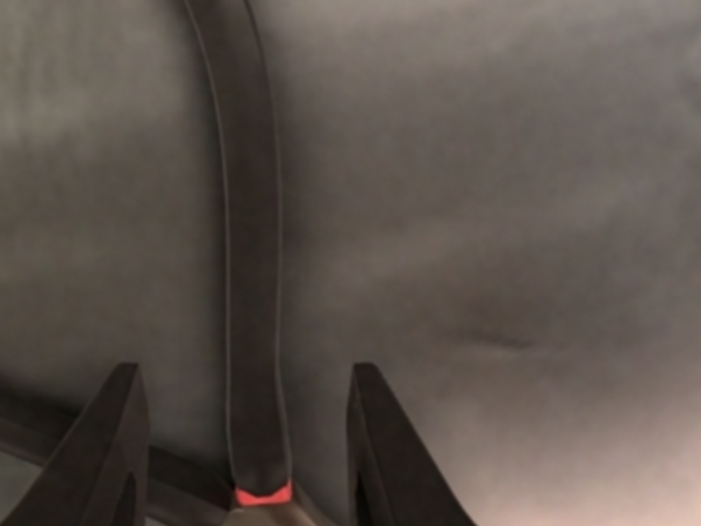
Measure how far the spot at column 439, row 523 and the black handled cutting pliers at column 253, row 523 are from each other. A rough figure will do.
7 cm
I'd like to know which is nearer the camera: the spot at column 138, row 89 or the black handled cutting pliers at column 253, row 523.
the spot at column 138, row 89
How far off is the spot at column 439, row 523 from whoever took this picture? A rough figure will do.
7 cm
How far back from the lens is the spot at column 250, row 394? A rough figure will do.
13 cm
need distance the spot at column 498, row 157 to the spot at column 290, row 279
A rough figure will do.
4 cm
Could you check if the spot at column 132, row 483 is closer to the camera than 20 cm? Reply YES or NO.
YES
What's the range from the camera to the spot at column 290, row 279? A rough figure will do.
13 cm
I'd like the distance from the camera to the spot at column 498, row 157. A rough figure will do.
13 cm
